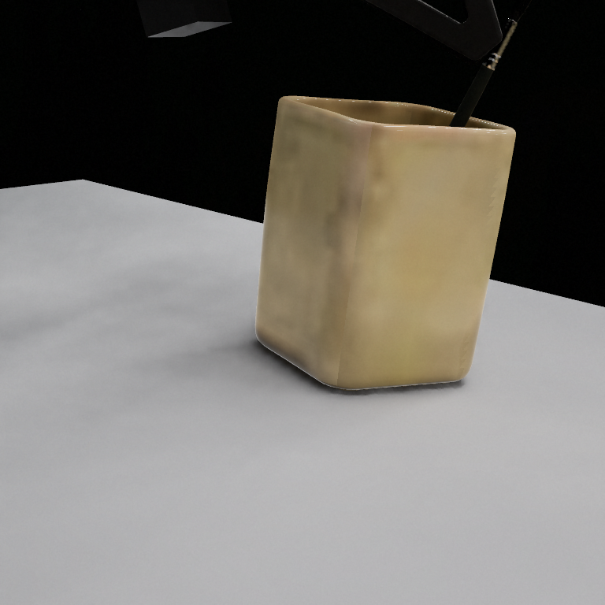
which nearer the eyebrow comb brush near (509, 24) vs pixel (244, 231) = eyebrow comb brush near (509, 24)
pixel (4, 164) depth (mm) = 2189
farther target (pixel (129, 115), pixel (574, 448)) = pixel (129, 115)
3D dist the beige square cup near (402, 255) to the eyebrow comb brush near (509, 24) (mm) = 103
